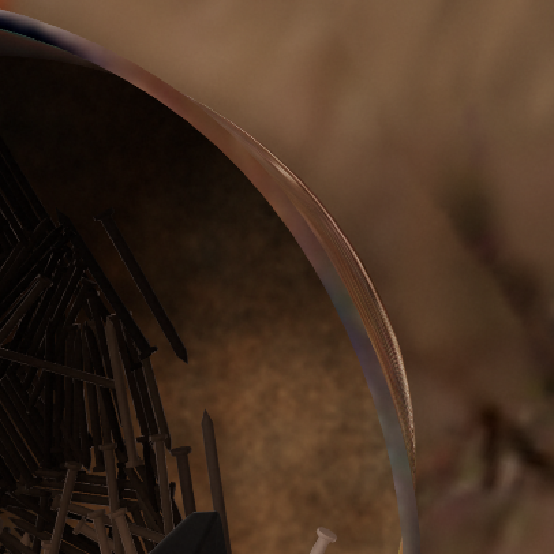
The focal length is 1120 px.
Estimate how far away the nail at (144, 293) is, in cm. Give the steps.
Real size ≈ 2.1 cm
Edge pixels: (102, 211), (178, 357)
Apparent size = √((178 - 102)² + (357 - 211)²) = 165 px
Depth = focal length × real size / apparent size = 1120 × 2.1 / 165 = 14.3 cm
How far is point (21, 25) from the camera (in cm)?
10.7
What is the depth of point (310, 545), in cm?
15.0
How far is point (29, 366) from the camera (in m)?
0.146
